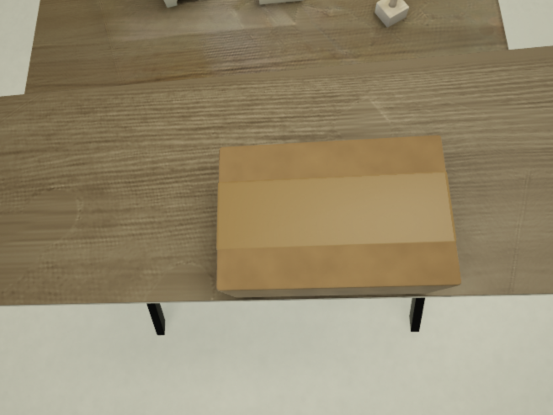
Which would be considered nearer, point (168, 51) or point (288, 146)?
point (288, 146)

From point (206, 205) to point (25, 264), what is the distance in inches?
6.29

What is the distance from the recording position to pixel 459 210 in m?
0.31

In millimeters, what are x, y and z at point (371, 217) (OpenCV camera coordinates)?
(59, 6, 245)

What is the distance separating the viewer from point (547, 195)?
306mm

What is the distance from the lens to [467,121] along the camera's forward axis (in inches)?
12.95

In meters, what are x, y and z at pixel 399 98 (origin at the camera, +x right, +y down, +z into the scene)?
(0.105, -0.094, 0.340)

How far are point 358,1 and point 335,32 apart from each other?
0.06 metres

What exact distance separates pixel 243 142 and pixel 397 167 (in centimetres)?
14.0

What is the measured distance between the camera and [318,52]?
0.51 m

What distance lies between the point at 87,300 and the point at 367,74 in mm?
303

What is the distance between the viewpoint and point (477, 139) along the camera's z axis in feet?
1.06

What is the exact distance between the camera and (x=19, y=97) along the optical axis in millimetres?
372

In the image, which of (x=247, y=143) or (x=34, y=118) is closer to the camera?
(x=247, y=143)

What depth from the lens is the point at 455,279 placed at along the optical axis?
23.1 centimetres

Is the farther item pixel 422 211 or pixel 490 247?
pixel 490 247

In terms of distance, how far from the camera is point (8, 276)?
0.32 metres
